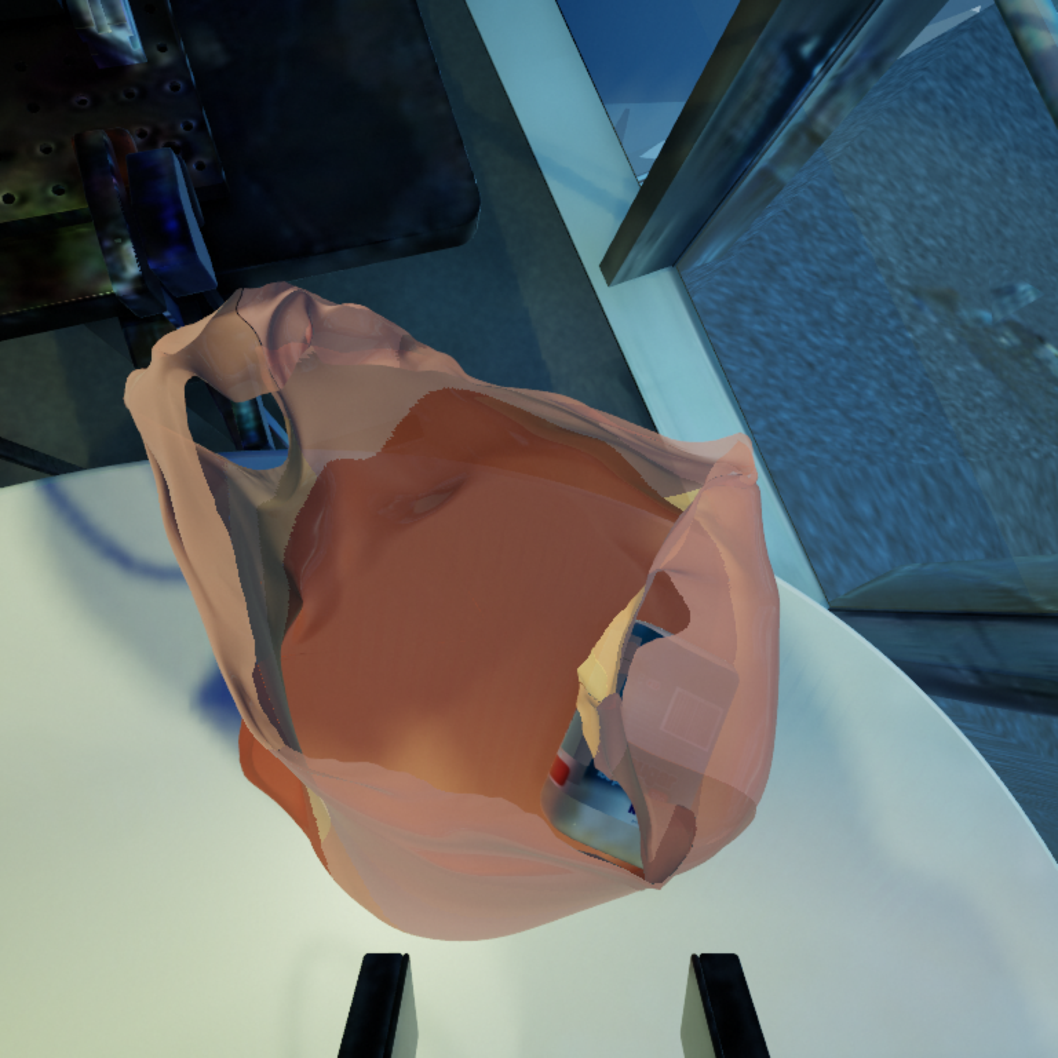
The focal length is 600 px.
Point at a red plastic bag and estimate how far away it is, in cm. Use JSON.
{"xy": [405, 536], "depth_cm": 28.4}
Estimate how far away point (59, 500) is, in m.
0.259
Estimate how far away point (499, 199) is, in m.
1.453
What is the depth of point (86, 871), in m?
0.246
